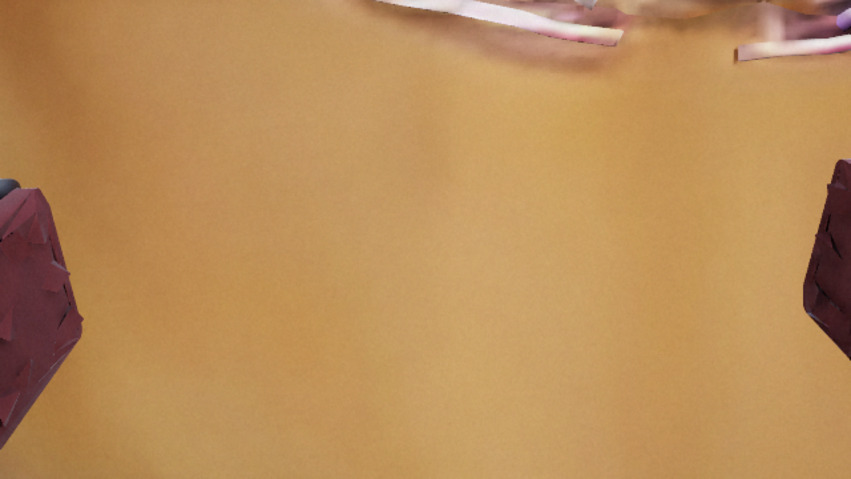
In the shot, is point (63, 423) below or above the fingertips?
below
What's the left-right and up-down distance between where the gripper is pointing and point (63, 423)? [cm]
left: 7.7 centimeters, down: 7.0 centimeters
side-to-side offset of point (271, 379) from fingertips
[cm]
left: 3.4 centimeters
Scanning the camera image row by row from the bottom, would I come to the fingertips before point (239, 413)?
no
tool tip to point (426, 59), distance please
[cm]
9.7 centimeters
